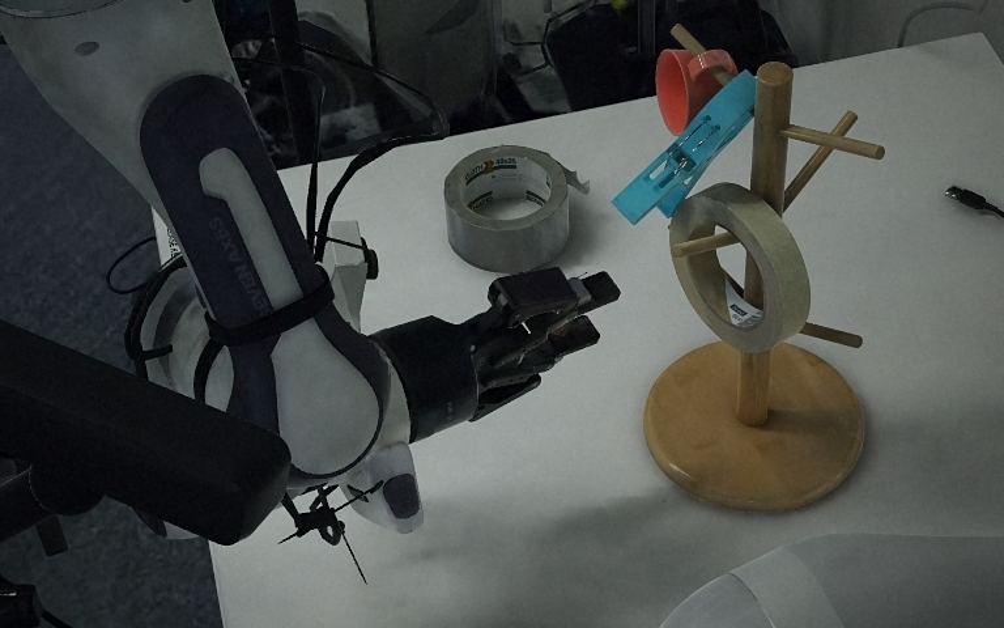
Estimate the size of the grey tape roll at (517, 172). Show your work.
Actual size ~ 11.2 cm
Edges: (444, 179), (568, 236)
Size in pixels = sqrt((568 - 444)**2 + (236 - 179)**2) = 136 px
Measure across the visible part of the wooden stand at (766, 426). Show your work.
Actual size ~ 16.3 cm
Edges: (643, 424), (864, 429)
Size in pixels = sqrt((864 - 643)**2 + (429 - 424)**2) = 221 px
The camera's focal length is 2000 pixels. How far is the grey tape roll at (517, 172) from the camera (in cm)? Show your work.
Distance from the camera = focal length * actual size / size in pixels = 2000 * 11.2 / 136 = 164.7 cm
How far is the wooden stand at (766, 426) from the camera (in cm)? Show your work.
Distance from the camera = focal length * actual size / size in pixels = 2000 * 16.3 / 221 = 147.5 cm
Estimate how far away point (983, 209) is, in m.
1.65
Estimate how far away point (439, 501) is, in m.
1.47
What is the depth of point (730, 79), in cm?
129.1
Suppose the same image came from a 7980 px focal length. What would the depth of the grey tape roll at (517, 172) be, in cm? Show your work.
Distance from the camera = focal length * actual size / size in pixels = 7980 * 11.2 / 136 = 657.2 cm
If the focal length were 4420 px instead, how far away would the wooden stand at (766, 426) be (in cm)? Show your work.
Distance from the camera = focal length * actual size / size in pixels = 4420 * 16.3 / 221 = 326.0 cm
